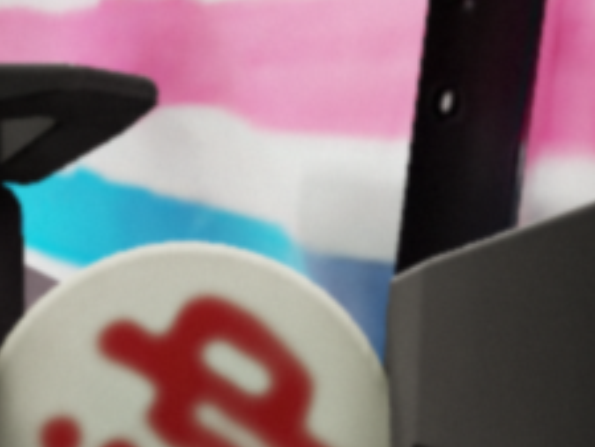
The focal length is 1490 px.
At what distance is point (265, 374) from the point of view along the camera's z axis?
0.090 meters

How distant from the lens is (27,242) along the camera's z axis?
1228 millimetres

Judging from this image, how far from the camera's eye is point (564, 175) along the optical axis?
0.595m

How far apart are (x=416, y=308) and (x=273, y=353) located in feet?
0.053

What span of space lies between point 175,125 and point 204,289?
0.905 metres

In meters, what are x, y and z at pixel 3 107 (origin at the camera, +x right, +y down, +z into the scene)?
(-0.037, -0.015, 0.189)

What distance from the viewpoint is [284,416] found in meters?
0.090

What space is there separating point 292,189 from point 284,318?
722mm

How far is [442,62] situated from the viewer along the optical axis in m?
0.584

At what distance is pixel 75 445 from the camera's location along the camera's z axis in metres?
0.089

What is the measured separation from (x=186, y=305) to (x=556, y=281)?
0.144ft

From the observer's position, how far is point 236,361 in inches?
3.57

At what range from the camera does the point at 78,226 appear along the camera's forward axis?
115.1 centimetres

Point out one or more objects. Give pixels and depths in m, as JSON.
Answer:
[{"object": "red general", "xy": [191, 421], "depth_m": 0.090}]

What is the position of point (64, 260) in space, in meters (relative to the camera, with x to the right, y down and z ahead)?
(-0.184, 0.029, 1.175)
